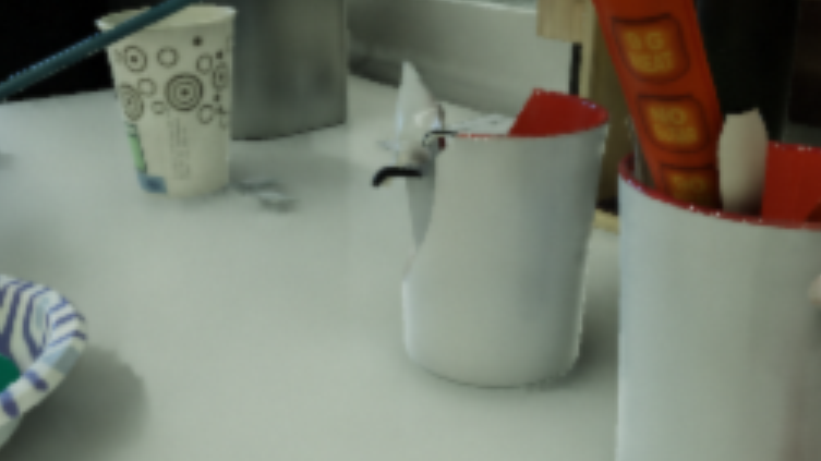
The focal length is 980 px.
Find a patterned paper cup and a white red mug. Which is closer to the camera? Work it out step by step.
Patterned paper cup: at (161, 125), depth ≈ 61.4 cm
White red mug: at (479, 295), depth ≈ 38.6 cm
Comparison: 38.6 < 61.4
Closer to the camera: white red mug
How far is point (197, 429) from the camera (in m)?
0.375
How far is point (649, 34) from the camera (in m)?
0.242
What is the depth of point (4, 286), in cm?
41.5
